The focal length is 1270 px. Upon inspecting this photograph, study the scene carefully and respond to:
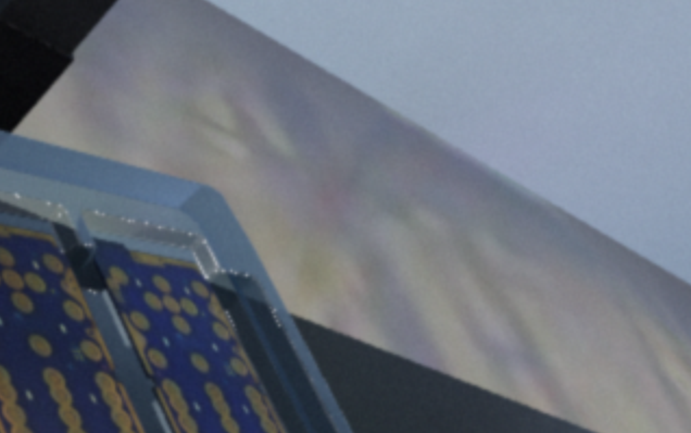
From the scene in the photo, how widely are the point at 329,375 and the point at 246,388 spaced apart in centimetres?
6.9

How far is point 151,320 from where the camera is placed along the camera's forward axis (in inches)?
13.25

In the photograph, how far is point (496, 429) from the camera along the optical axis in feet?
1.57

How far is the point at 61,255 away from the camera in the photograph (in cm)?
32.7

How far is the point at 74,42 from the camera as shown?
679mm

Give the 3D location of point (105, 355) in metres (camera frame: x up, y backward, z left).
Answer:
(-0.034, -0.312, 0.059)

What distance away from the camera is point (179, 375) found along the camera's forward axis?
329 mm

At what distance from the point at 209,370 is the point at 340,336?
0.336 feet

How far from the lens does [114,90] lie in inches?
81.15

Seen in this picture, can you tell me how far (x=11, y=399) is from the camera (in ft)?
0.91

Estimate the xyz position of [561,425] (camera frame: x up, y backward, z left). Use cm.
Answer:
(-8.7, -52.6, -9.0)

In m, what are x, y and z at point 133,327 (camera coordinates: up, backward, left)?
(-0.029, -0.329, 0.055)

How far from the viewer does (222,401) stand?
13.20 inches

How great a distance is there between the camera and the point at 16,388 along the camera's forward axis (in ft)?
0.92
